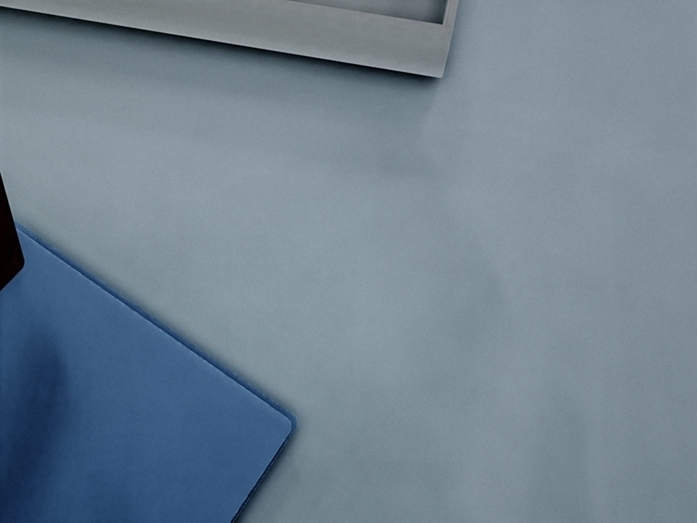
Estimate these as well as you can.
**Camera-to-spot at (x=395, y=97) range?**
Close to 0.141 metres.

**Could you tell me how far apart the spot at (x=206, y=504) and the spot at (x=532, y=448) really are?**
Around 0.064 metres.

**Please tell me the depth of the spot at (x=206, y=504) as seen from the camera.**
Somewhere near 0.116 metres.

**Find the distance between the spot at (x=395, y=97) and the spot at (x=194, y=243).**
It comes to 0.055 metres.

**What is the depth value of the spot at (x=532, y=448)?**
I'd estimate 0.127 metres.

